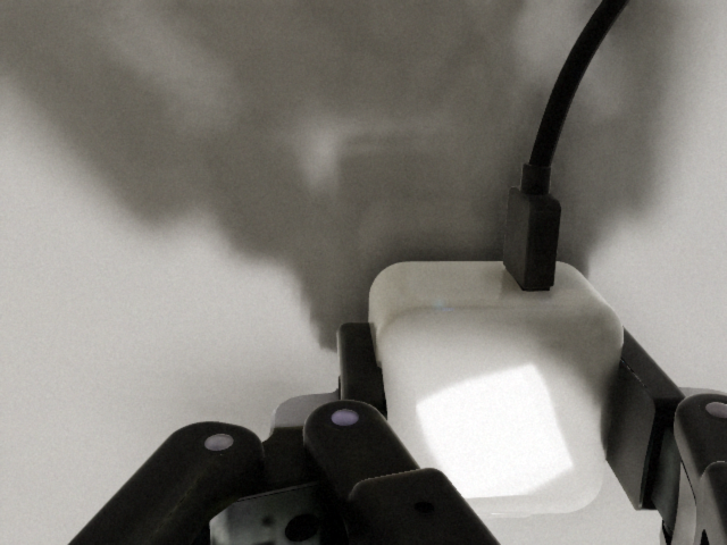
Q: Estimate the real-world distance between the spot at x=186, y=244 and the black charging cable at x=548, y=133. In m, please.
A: Going straight from the spot at x=186, y=244 to the black charging cable at x=548, y=133 covers 0.077 metres.
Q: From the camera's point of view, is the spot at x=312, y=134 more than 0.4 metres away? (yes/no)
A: no
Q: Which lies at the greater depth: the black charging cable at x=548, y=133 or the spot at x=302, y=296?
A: Of the black charging cable at x=548, y=133 and the spot at x=302, y=296, the one sitting further away is the spot at x=302, y=296.
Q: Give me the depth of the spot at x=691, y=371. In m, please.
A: The spot at x=691, y=371 is at a depth of 0.184 metres.
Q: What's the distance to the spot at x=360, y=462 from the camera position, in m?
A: The spot at x=360, y=462 lies at roughly 0.107 metres from the camera.
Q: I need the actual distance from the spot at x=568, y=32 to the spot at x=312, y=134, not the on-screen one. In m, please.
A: The distance of the spot at x=568, y=32 from the spot at x=312, y=134 is about 0.054 metres.
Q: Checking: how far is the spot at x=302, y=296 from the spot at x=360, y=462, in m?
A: In the real scene, the spot at x=302, y=296 and the spot at x=360, y=462 are separated by 0.069 metres, point to point.
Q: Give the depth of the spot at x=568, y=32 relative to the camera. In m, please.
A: The spot at x=568, y=32 is at a depth of 0.155 metres.
